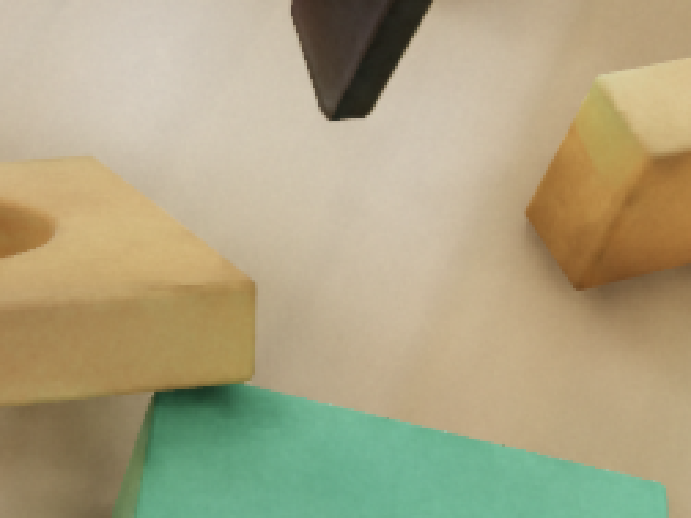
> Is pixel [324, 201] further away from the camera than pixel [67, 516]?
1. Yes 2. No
1
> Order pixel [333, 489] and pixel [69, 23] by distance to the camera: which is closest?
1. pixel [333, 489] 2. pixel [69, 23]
1
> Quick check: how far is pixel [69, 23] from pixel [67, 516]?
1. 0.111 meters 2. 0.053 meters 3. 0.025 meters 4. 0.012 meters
1
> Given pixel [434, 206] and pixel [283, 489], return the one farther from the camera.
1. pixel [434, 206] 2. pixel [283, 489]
1
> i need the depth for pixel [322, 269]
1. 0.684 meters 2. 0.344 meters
2
